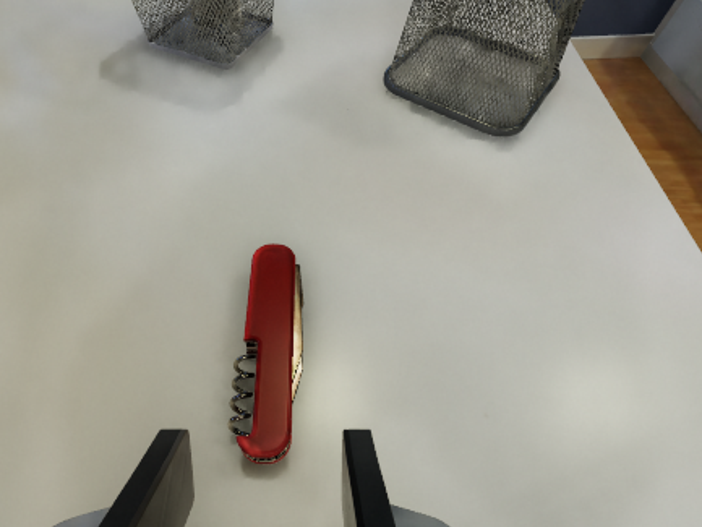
Distance and direction, both horizontal and vertical, from the gripper's aim to the gray mesh pen holder at [221, 59]? left: 4.8 centimetres / up: 15.5 centimetres
Estimate how far from the lens the red pocket knife at [271, 269] is. approx. 17.9 centimetres
Lateral offset, tool tip to the point at [558, 321]? right: 12.3 centimetres
Question for the scene: gripper goes 9.9 centimetres ahead in its facing direction — is the gray mesh pen holder at [221, 59] still beyond it? True or false? true
aligned with the point at [208, 253] within 3.8 centimetres? True or false? false
